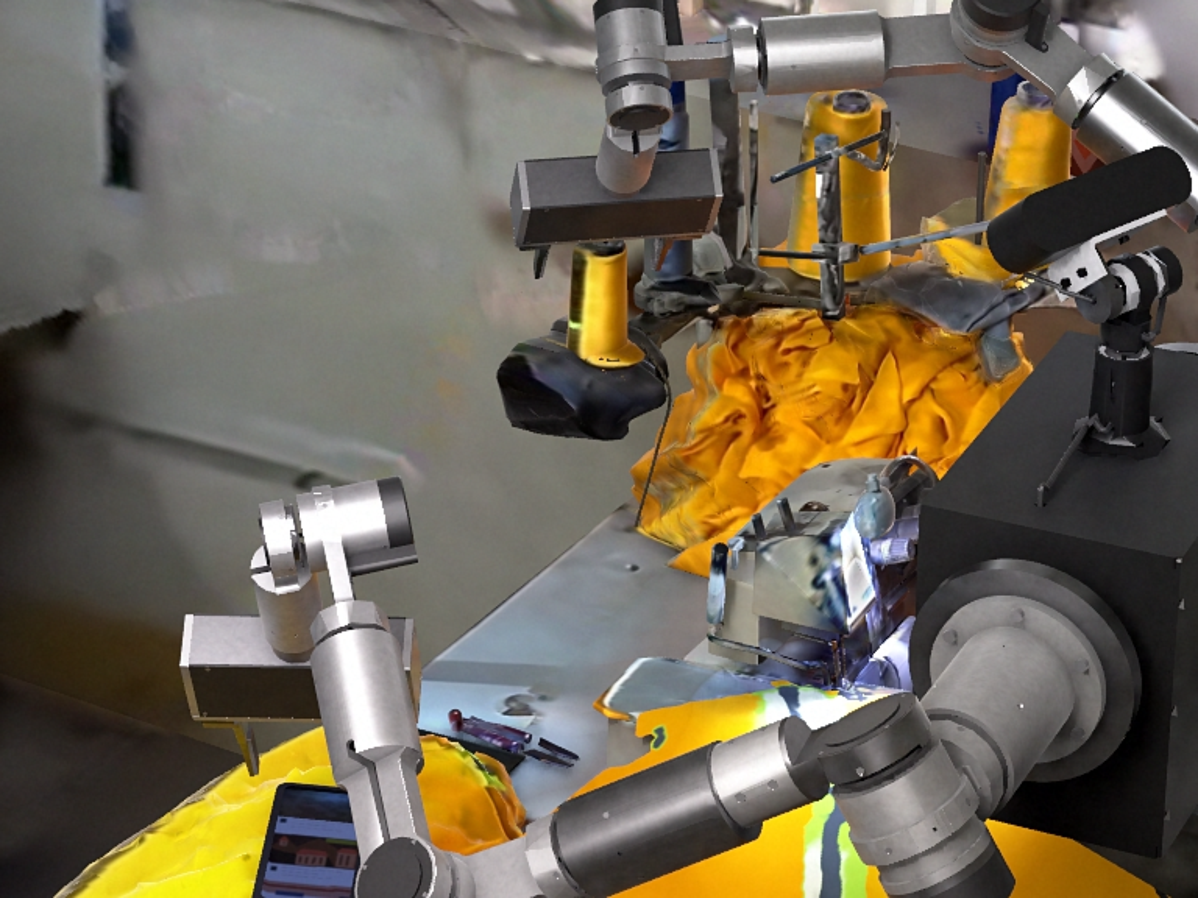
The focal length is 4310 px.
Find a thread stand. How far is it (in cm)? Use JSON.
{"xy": [730, 282], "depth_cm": 376.4}
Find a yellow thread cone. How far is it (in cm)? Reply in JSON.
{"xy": [601, 270], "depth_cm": 356.2}
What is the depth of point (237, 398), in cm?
468.8
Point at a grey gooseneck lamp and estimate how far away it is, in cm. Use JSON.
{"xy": [868, 510], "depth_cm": 336.1}
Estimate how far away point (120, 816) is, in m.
4.794
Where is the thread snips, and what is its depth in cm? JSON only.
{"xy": [476, 727], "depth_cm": 356.2}
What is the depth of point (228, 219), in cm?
459.0
